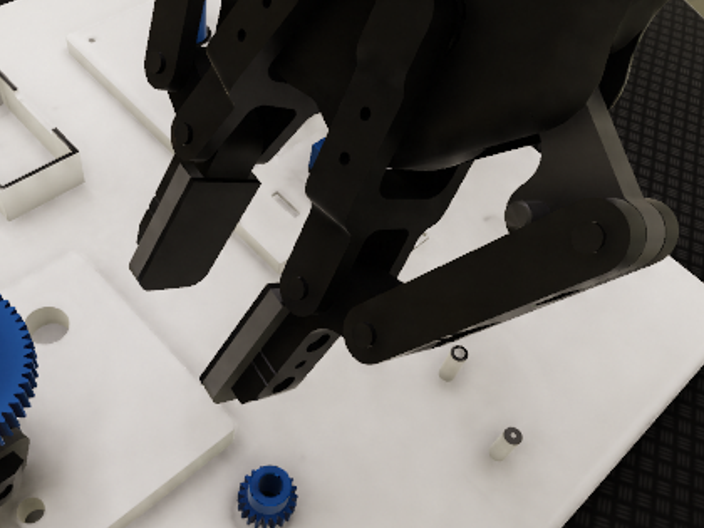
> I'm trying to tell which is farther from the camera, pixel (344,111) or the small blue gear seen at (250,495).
The small blue gear seen at (250,495).
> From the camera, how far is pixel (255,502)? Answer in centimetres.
26 cm.
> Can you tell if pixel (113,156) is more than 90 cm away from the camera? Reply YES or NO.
NO.
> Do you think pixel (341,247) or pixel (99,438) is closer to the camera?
Pixel (341,247).
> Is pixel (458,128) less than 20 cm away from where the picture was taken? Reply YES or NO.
YES.
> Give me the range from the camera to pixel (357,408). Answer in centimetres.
31 cm.
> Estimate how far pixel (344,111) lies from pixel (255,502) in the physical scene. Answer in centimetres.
17 cm.
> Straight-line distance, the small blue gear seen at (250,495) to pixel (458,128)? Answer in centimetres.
18 cm.
